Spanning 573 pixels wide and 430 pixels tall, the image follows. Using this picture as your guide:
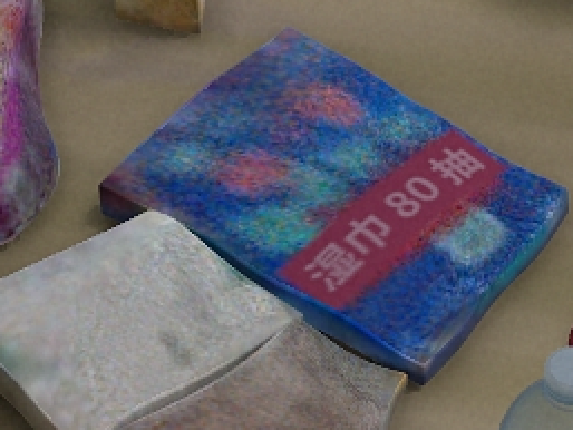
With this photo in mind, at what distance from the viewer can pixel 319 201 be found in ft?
5.790

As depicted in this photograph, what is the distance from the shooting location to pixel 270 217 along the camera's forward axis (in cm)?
176.1

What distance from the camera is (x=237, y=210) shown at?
176.5 cm

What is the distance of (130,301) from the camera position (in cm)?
171.5

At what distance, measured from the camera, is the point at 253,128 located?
180.5cm

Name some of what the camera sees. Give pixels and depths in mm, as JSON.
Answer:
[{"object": "blue flat soft pack", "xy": [360, 199], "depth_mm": 1763}, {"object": "white flat packet", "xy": [112, 333], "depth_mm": 1698}]

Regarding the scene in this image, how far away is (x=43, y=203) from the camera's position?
1.800 metres

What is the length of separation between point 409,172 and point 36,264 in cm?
22.8

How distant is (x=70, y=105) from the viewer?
6.111 ft

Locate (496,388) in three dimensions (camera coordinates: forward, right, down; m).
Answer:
(1.710, 0.120, 0.099)

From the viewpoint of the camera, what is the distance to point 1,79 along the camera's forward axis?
71.15 inches

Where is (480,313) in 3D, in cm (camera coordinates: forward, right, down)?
(173.5, 11.2, 5.7)

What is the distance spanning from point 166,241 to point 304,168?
0.328 feet
